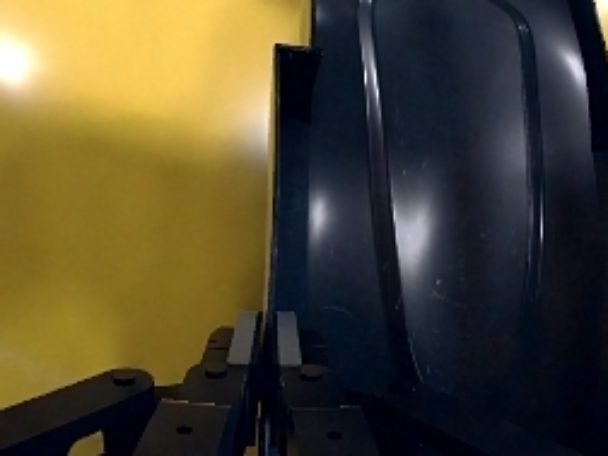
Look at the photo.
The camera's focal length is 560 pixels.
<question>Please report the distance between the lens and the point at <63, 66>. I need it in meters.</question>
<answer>The point at <63, 66> sits about 0.237 m away.</answer>
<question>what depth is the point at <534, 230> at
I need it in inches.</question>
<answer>Somewhere near 7.8 in.</answer>
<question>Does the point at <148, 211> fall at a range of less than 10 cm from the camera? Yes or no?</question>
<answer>no</answer>
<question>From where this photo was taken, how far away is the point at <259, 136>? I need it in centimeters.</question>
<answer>Roughly 23.3 cm from the viewpoint.</answer>
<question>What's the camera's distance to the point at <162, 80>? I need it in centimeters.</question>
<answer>About 23.8 cm.</answer>
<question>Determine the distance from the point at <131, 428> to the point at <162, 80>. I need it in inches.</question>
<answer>It comes to 6.9 in.</answer>
